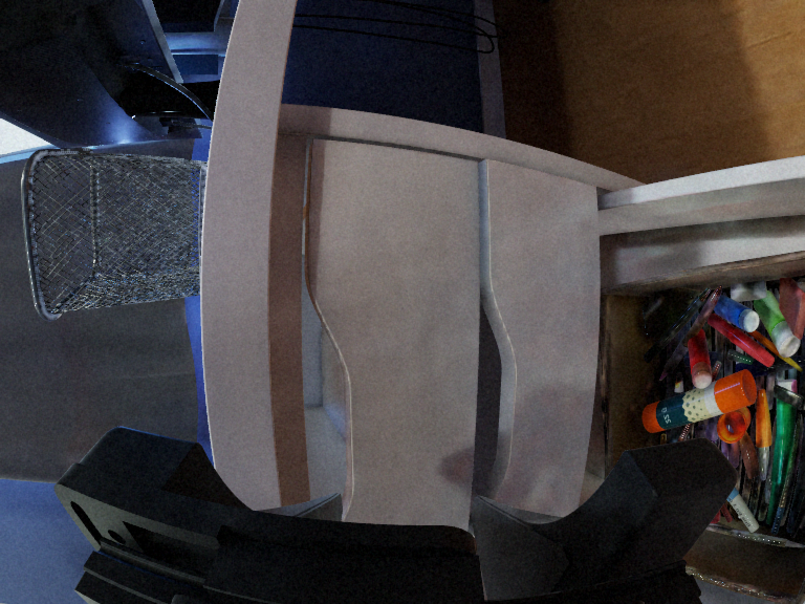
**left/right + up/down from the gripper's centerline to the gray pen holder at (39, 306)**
Shift 201 mm left and 78 mm up.

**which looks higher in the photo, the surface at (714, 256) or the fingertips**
In the photo, the surface at (714, 256) appears higher than the fingertips.

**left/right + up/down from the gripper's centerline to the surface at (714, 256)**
Shift 280 mm right and 76 mm up.

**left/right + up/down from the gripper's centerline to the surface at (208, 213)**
Shift 90 mm left and 114 mm up.

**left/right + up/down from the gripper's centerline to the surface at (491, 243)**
Shift 47 mm right and 86 mm up.

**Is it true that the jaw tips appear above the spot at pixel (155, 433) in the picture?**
No.

